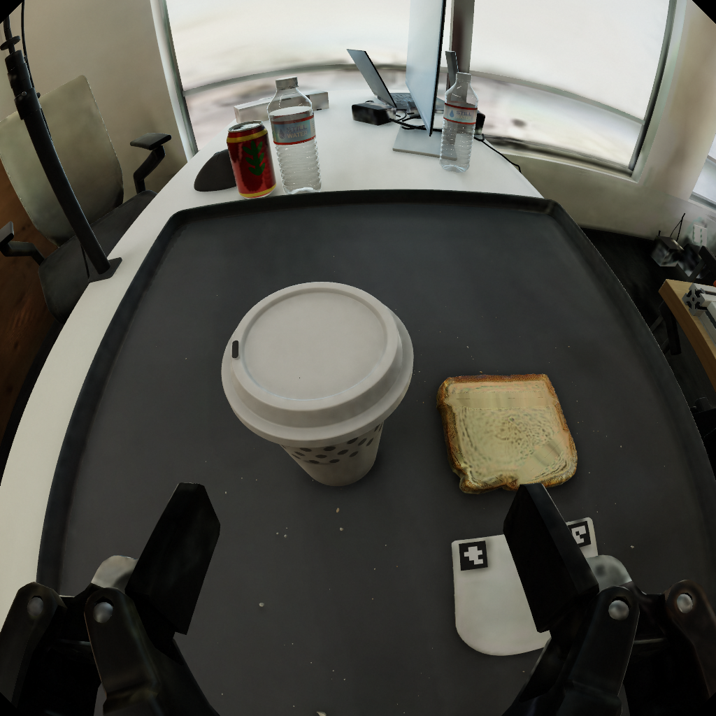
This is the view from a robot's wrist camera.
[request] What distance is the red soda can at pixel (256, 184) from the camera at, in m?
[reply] ~0.467 metres.
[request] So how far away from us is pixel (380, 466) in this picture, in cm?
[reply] ~23.7 centimetres.
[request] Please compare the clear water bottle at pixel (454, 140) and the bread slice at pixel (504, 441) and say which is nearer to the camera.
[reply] The bread slice.
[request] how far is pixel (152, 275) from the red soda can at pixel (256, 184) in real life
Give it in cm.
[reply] ~21.5 centimetres.
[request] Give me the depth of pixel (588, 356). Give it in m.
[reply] ~0.290 metres.
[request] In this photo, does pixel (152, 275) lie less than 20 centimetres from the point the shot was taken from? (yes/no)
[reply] No.
